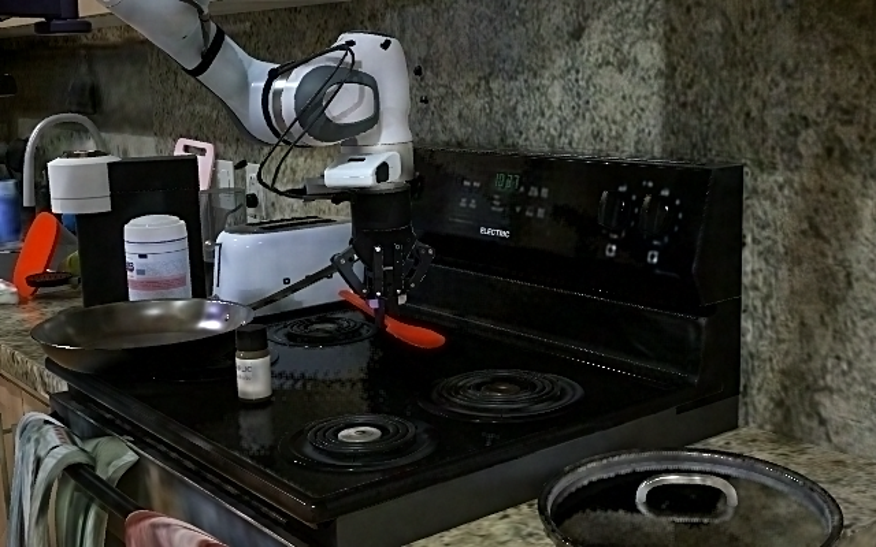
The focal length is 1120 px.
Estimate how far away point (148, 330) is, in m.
1.744
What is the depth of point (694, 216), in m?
1.364
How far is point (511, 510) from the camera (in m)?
1.206
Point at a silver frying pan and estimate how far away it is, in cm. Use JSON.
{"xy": [129, 337], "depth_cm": 171.8}
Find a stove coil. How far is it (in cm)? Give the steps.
Position in the image: (300, 331)
Endpoints: (283, 327), (361, 327)
Apparent size = 361 − 283 = 78 px
Physical size ≈ 12.9 cm
Distance = focal length × physical size ÷ apparent size = 1120 × 12.9 ÷ 78 = 185.2 cm
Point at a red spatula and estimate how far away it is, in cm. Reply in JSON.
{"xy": [411, 334], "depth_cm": 133.4}
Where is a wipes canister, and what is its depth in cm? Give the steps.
Position in the image: (145, 235)
Endpoints: (126, 259), (188, 255)
Apparent size = √((188 − 126)² + (259 − 255)²) = 62 px
Physical size ≈ 10.6 cm
Distance = focal length × physical size ÷ apparent size = 1120 × 10.6 ÷ 62 = 191.5 cm
